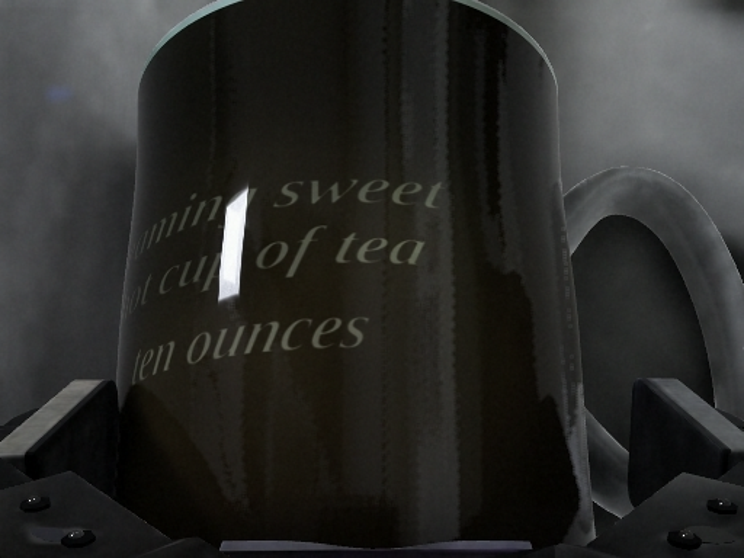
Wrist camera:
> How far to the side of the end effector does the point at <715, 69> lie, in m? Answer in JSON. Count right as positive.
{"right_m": 0.083}
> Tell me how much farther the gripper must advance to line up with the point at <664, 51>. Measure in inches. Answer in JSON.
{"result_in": 2.8}
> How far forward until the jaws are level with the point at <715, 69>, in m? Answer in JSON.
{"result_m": 0.064}
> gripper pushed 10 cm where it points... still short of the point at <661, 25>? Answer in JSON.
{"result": false}
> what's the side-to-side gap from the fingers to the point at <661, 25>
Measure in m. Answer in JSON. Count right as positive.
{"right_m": 0.073}
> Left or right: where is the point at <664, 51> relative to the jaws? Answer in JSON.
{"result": "right"}
